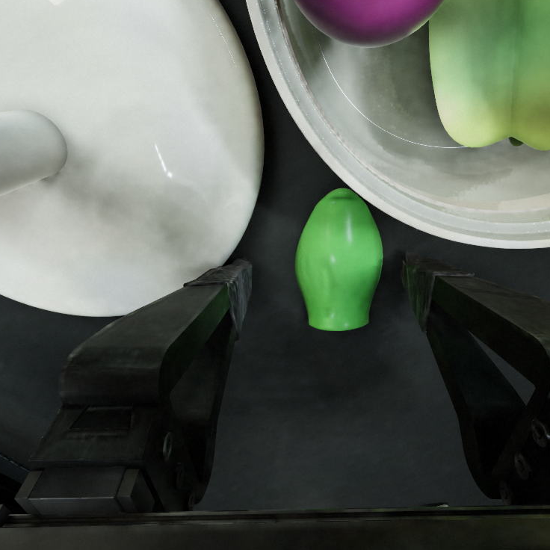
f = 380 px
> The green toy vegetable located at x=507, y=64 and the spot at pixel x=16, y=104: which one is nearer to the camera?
The green toy vegetable located at x=507, y=64 is nearer.
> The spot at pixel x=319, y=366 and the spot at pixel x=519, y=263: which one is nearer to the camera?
The spot at pixel x=519, y=263 is nearer.
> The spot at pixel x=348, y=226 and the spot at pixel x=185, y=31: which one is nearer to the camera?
The spot at pixel x=185, y=31 is nearer.
